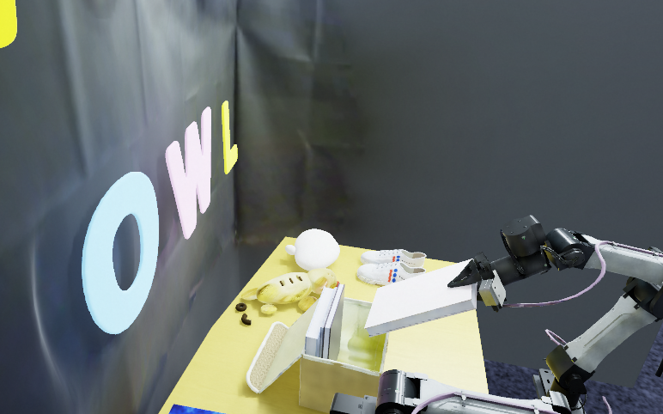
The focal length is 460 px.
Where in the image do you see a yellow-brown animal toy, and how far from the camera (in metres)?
(313,281), 1.537 metres

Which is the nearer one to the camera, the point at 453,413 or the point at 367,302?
the point at 453,413

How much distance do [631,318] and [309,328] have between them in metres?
0.718

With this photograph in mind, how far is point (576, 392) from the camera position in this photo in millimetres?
1145

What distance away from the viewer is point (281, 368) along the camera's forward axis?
1.146m

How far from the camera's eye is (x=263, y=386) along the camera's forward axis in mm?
1180

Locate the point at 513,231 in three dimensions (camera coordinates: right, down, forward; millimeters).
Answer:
(375, 51, 978)

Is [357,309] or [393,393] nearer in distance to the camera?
[393,393]

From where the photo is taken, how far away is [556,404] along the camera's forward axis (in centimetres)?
67.9

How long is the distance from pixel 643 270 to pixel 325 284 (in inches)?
33.74

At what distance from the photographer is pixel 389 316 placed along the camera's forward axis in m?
1.071

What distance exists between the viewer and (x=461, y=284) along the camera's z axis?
1.040 metres

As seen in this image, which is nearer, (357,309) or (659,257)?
(659,257)

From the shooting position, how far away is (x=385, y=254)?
174.0 cm

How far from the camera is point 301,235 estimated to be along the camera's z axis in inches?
69.83

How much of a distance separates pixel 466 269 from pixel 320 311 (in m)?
0.370

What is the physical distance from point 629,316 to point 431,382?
625mm

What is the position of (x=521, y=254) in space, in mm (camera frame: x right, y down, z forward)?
(395, 100, 990)
